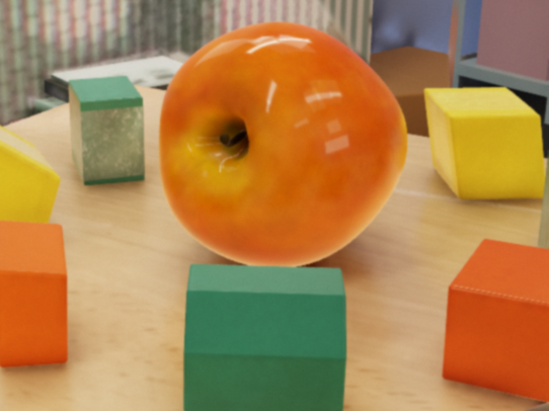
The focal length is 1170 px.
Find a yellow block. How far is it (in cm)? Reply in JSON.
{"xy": [483, 140], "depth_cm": 42.0}
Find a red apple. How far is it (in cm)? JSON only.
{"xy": [302, 111], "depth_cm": 33.2}
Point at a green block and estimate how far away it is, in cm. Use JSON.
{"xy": [275, 343], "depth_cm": 26.6}
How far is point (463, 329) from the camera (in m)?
0.299
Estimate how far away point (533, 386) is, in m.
0.295
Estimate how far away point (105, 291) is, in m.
0.359
